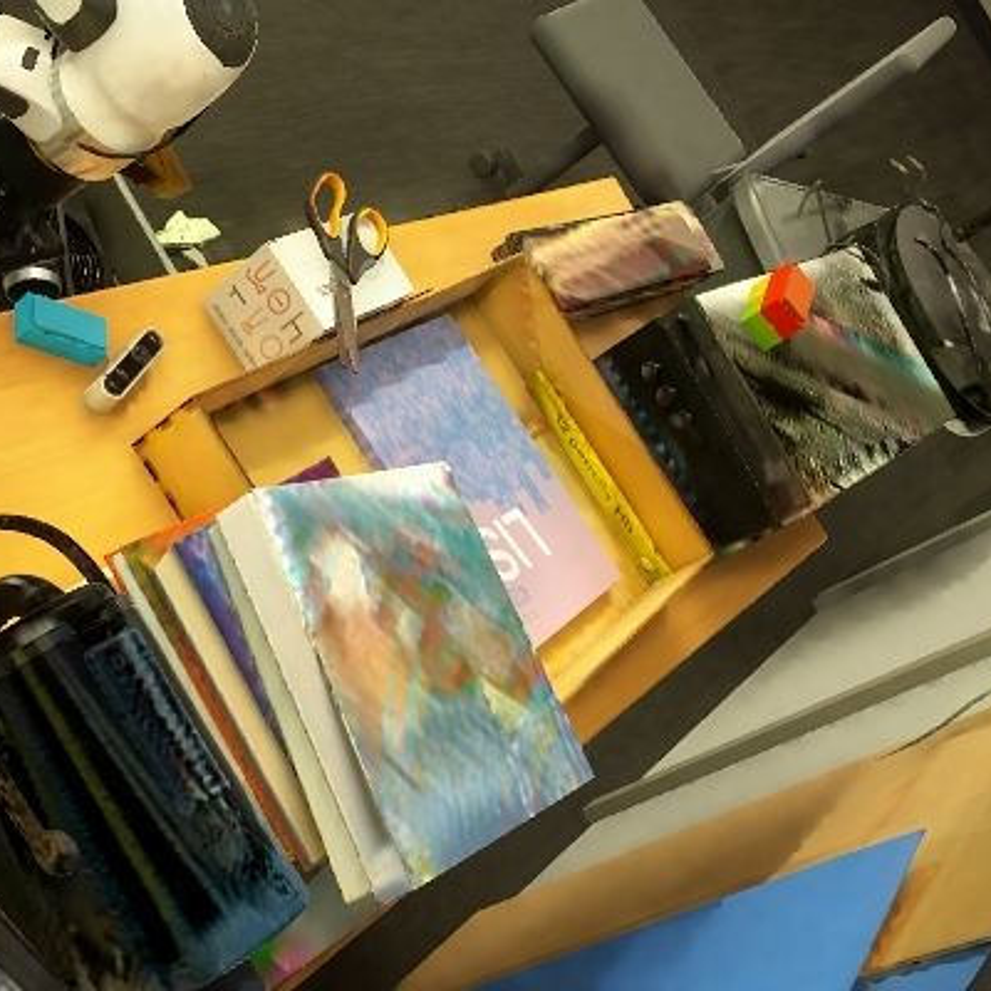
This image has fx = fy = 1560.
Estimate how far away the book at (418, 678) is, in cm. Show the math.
Actual size ≈ 22.8 cm
Edge pixels: (334, 478), (488, 844)
Size in the image = √((488 − 334)² + (844 − 478)²) = 397 px
Distance from the camera = focal length × actual size ÷ size in the image = 1560 × 22.8 ÷ 397 = 89.6 cm
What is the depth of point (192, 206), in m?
2.807
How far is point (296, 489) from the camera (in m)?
0.884
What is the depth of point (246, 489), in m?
1.096
